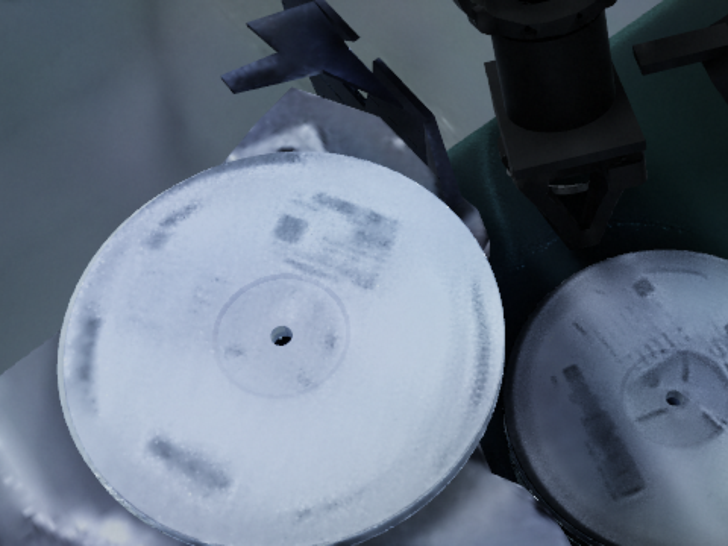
- range to the spot at x=9, y=188 (centimetres): 170.9
- point-to-point distance the spot at x=299, y=372–the spot at x=616, y=313 (centimetres): 25.4
- which nearer the spot at x=616, y=313 vs the spot at x=55, y=452: spot at x=55, y=452
